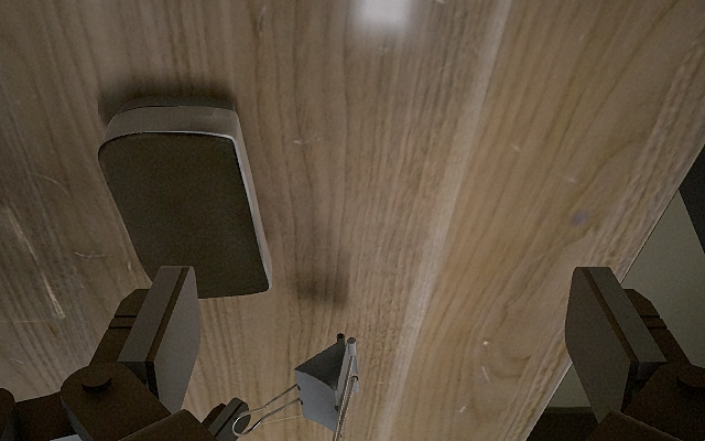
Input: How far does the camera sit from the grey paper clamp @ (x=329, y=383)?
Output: Roughly 410 mm from the viewpoint.
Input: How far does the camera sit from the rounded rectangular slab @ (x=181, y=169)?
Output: Roughly 311 mm from the viewpoint.
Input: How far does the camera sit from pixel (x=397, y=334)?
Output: Roughly 464 mm from the viewpoint.
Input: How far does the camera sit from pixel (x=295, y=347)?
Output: Roughly 474 mm from the viewpoint.
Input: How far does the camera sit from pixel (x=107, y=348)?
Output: Roughly 144 mm from the viewpoint.
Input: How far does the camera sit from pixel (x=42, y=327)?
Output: Roughly 453 mm from the viewpoint.
